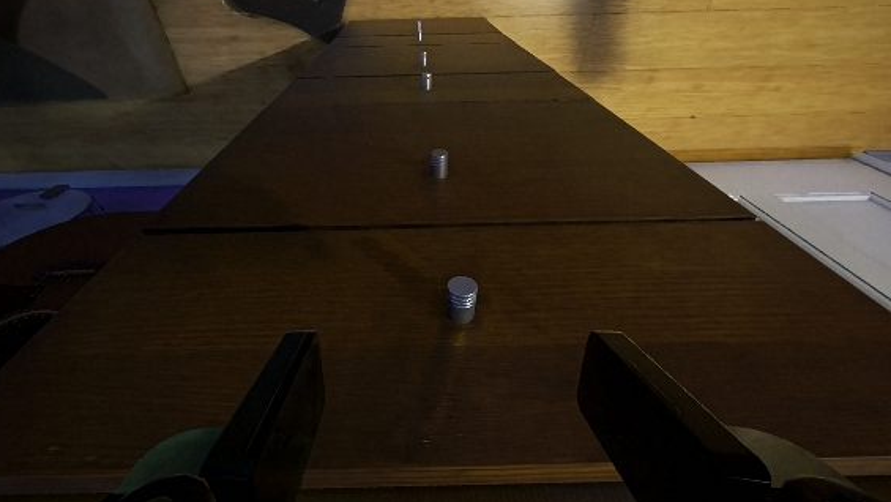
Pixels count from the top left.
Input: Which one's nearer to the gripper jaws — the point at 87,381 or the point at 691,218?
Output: the point at 87,381
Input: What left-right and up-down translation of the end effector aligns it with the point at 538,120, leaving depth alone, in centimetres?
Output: right: 10.8 centimeters / up: 6.4 centimeters
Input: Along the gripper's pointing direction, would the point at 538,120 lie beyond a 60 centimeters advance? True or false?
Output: false
